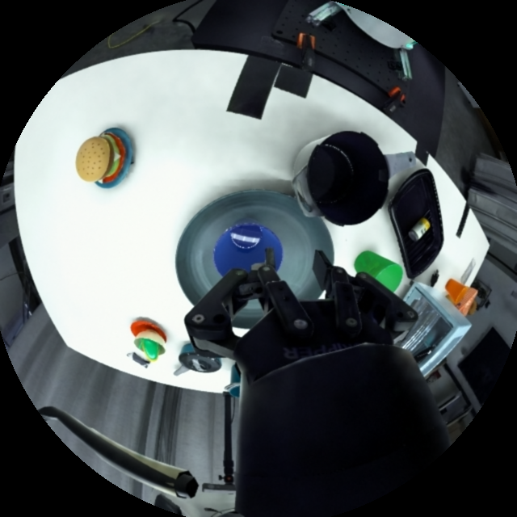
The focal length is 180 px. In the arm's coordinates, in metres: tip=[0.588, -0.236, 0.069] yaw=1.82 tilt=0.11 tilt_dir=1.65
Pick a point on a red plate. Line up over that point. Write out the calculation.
Red plate: pixel (140, 325)
Going straight down, the gripper lands at: (274, 222)
Offset right in the picture ≈ -0.300 m
Offset up in the picture ≈ -0.235 m
Picture right, in the arm's axes = (cos(yaw), sin(yaw)) = (cos(1.82), sin(1.82)) = (-0.247, 0.969)
Picture up, in the arm's axes = (-sin(yaw), cos(yaw)) = (-0.969, -0.247)
Move = offset right * picture right + offset up * picture up = -0.300 * (-0.247, 0.969) + (-0.235) * (-0.969, -0.247) = (0.302, -0.233) m
Target = tip + move = (0.588, -0.236) + (0.302, -0.233) = (0.890, -0.469) m
Distance to move = sqrt(0.302^2 + (-0.233)^2) = 0.381 m
Already lined up (within 0.02 m)? 0.381 >= 0.02, so no
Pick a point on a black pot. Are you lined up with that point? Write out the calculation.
Black pot: pixel (356, 161)
Going straight down, the gripper lands at: (274, 222)
Offset right in the picture ≈ 0.120 m
Offset up in the picture ≈ 0.108 m
Picture right, in the arm's axes = (cos(yaw), sin(yaw)) = (cos(1.82), sin(1.82)) = (-0.247, 0.969)
Picture up, in the arm's axes = (-sin(yaw), cos(yaw)) = (-0.969, -0.247)
Move = offset right * picture right + offset up * picture up = 0.120 * (-0.247, 0.969) + 0.108 * (-0.969, -0.247) = (-0.134, 0.090) m
Target = tip + move = (0.588, -0.236) + (-0.134, 0.090) = (0.454, -0.146) m
Distance to move = sqrt((-0.134)^2 + 0.090^2) = 0.161 m
Lined up (within 0.02 m)? 0.161 >= 0.02, so no
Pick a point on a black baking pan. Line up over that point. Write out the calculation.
Black baking pan: pixel (420, 254)
Going straight down, the gripper lands at: (274, 222)
Offset right in the picture ≈ 0.388 m
Offset up in the picture ≈ -0.062 m
Picture right, in the arm's axes = (cos(yaw), sin(yaw)) = (cos(1.82), sin(1.82)) = (-0.247, 0.969)
Picture up, in the arm's axes = (-sin(yaw), cos(yaw)) = (-0.969, -0.247)
Move = offset right * picture right + offset up * picture up = 0.388 * (-0.247, 0.969) + (-0.062) * (-0.969, -0.247) = (-0.036, 0.391) m
Target = tip + move = (0.588, -0.236) + (-0.036, 0.391) = (0.552, 0.155) m
Distance to move = sqrt((-0.036)^2 + 0.391^2) = 0.393 m
Already lined up (within 0.02 m)? 0.393 >= 0.02, so no
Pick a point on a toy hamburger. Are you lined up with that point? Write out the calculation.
Toy hamburger: pixel (97, 165)
Going straight down, the gripper lands at: (274, 222)
Offset right in the picture ≈ -0.239 m
Offset up in the picture ≈ 0.110 m
Picture right, in the arm's axes = (cos(yaw), sin(yaw)) = (cos(1.82), sin(1.82)) = (-0.247, 0.969)
Picture up, in the arm's axes = (-sin(yaw), cos(yaw)) = (-0.969, -0.247)
Move = offset right * picture right + offset up * picture up = -0.239 * (-0.247, 0.969) + 0.110 * (-0.969, -0.247) = (-0.048, -0.259) m
Target = tip + move = (0.588, -0.236) + (-0.048, -0.259) = (0.540, -0.495) m
Distance to move = sqrt((-0.048)^2 + (-0.259)^2) = 0.263 m
Lined up (within 0.02 m)? 0.263 >= 0.02, so no
